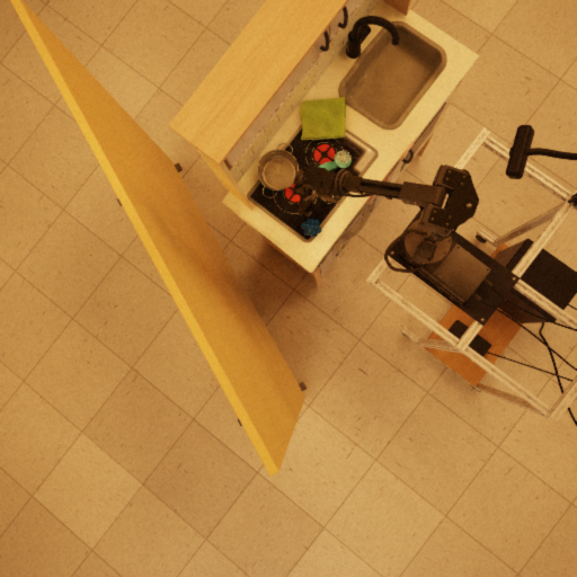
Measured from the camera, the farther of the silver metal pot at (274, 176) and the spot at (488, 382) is the spot at (488, 382).
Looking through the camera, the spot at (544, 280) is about 1.47 metres away.
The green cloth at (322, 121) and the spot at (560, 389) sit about 1.28 metres from each other.
